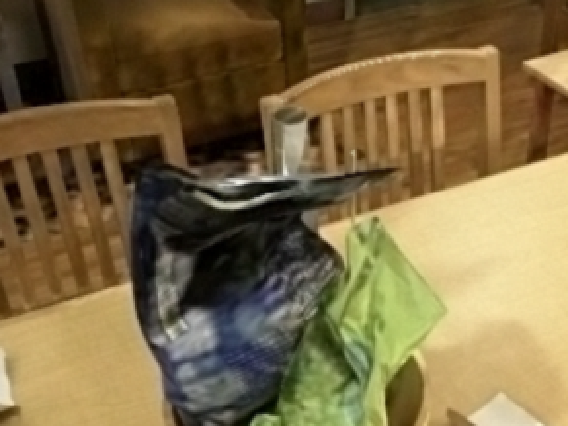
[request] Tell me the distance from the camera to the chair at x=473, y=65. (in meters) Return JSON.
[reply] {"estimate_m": 1.69}
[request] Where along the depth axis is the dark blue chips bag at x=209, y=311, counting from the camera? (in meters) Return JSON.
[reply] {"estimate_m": 0.93}
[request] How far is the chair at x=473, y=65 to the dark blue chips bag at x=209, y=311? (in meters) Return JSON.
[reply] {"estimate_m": 0.94}
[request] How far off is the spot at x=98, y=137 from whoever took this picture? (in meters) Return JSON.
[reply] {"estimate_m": 1.58}
